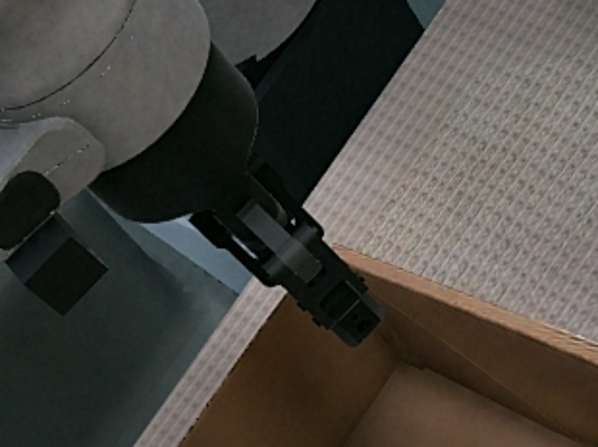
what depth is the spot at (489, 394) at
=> 989 mm
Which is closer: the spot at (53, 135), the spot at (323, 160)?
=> the spot at (53, 135)
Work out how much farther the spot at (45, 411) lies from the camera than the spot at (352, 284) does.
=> 483 mm
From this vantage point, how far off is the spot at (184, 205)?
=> 736 mm
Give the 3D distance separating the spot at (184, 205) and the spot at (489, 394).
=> 306 mm
